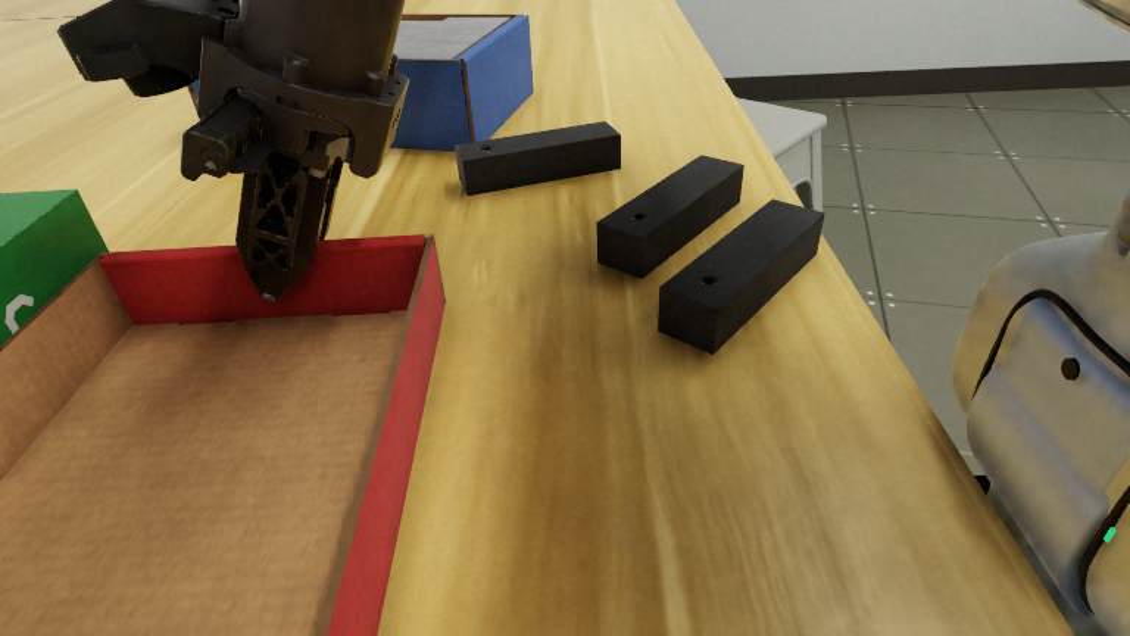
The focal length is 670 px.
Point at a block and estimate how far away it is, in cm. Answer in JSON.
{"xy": [655, 231], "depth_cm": 30.2}
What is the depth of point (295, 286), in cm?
28.2
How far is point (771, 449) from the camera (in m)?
0.220
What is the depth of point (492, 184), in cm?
39.1
